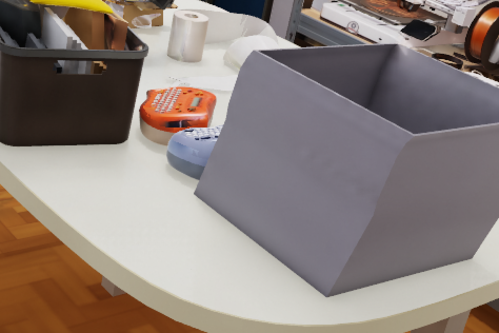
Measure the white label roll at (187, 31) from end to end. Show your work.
Real size: about 10.5 cm
Edges: (183, 61), (191, 11)
Size in the image = sqrt((191 - 183)^2 + (61 - 11)^2) = 51 px
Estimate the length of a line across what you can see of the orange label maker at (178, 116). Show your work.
Real size: about 11.9 cm
Edges: (139, 116), (212, 116)
Size in the image = 212 - 139 = 73 px
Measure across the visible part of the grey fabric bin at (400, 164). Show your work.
Real size: about 38.0 cm
Edges: (227, 109), (491, 227)
Size in the image = sqrt((491 - 227)^2 + (227 - 109)^2) = 289 px
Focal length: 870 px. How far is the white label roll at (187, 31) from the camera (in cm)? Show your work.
Depth = focal length * real size / size in the image = 870 * 10.5 / 51 = 179.1 cm
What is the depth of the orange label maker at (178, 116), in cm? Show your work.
Depth = focal length * real size / size in the image = 870 * 11.9 / 73 = 141.8 cm
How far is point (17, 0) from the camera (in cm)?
135.9
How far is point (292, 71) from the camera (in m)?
1.067
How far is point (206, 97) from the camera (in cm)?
142.0
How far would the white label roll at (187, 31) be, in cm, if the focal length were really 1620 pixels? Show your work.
Depth = focal length * real size / size in the image = 1620 * 10.5 / 51 = 333.5 cm
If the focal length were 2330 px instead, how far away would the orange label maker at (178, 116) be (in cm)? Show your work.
Depth = focal length * real size / size in the image = 2330 * 11.9 / 73 = 379.8 cm
